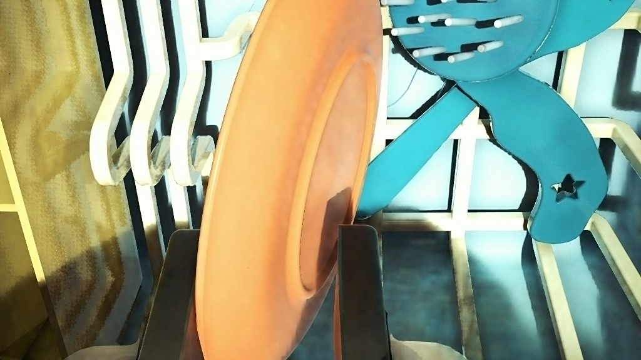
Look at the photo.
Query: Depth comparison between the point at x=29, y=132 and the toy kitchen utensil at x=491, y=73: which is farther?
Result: toy kitchen utensil at x=491, y=73
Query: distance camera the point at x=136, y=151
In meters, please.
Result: 0.159
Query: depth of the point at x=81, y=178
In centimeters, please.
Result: 17.3
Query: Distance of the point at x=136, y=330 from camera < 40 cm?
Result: yes
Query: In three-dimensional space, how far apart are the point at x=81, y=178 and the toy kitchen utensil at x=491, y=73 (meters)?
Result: 0.097
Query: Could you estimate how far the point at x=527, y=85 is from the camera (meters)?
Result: 0.185
